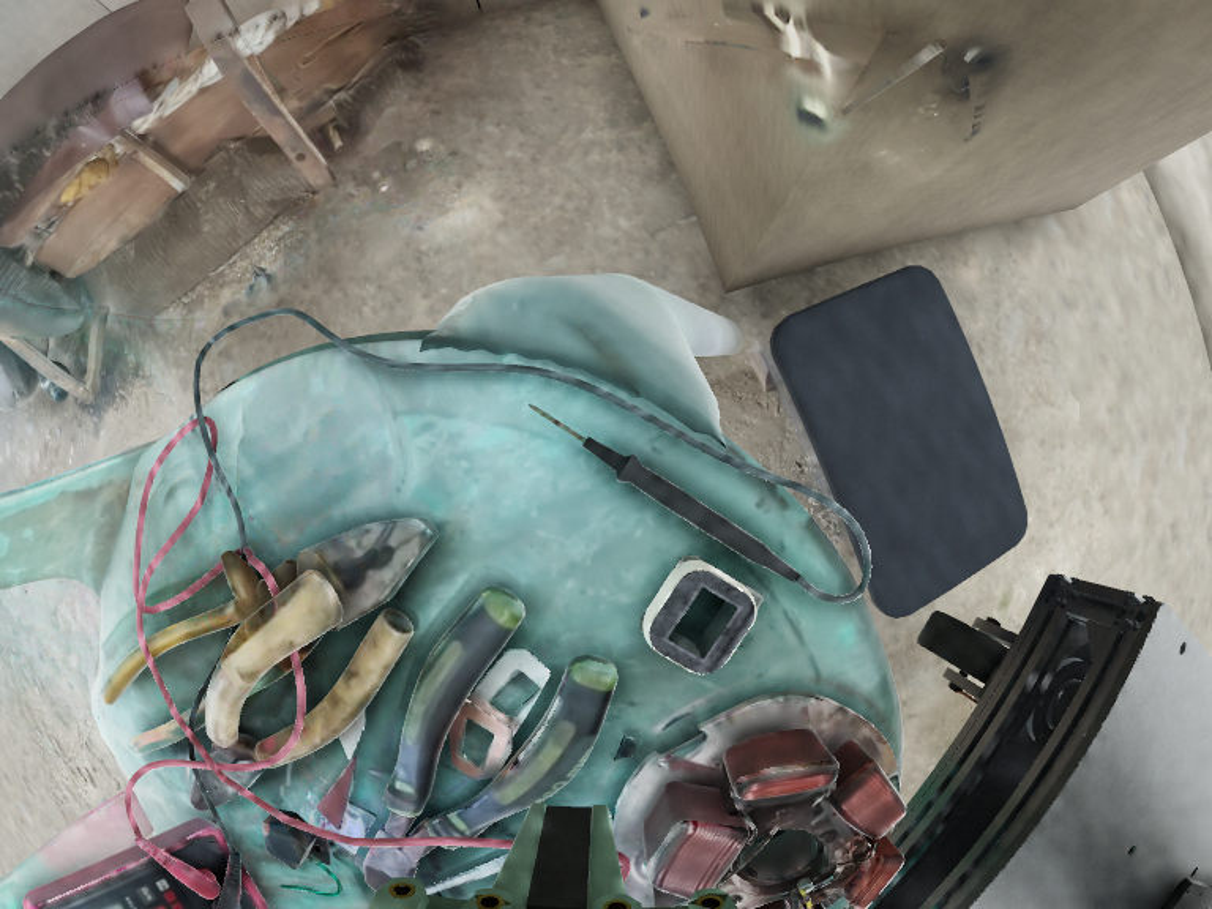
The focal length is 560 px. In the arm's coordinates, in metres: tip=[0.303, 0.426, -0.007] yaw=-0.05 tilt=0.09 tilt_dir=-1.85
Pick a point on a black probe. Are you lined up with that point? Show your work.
Black probe: pixel (655, 486)
Spot straight below the gripper: (579, 761)
Offset right in the image ≈ 0.027 m
Offset up in the image ≈ 0.105 m
Image right, in the arm's axes = (cos(yaw), sin(yaw)) = (cos(-0.05), sin(-0.05)) = (0.999, -0.050)
Image up, in the arm's axes = (-sin(yaw), cos(yaw)) = (0.050, 0.999)
Move = offset right * image right + offset up * image up = 0.027 * (0.999, -0.050) + 0.105 * (0.050, 0.999) = (0.032, 0.104) m
New position = tip + move = (0.303, 0.426) + (0.032, 0.104) = (0.335, 0.530) m
Distance to move = sqrt(0.032^2 + 0.104^2) = 0.109 m
Lined up (within 0.02 m)? 0.109 >= 0.02, so no
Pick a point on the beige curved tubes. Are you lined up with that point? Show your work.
Beige curved tubes: pixel (300, 611)
Spot straight below the gripper: (579, 761)
Offset right in the image ≈ -0.094 m
Offset up in the image ≈ 0.062 m
Image right, in the arm's axes = (cos(yaw), sin(yaw)) = (cos(-0.05), sin(-0.05)) = (0.999, -0.050)
Image up, in the arm's axes = (-sin(yaw), cos(yaw)) = (0.050, 0.999)
Move = offset right * image right + offset up * image up = -0.094 * (0.999, -0.050) + 0.062 * (0.050, 0.999) = (-0.091, 0.067) m
New position = tip + move = (0.303, 0.426) + (-0.091, 0.067) = (0.212, 0.493) m
Distance to move = sqrt((-0.091)^2 + 0.067^2) = 0.113 m
Lined up (within 0.02 m)? 0.113 >= 0.02, so no
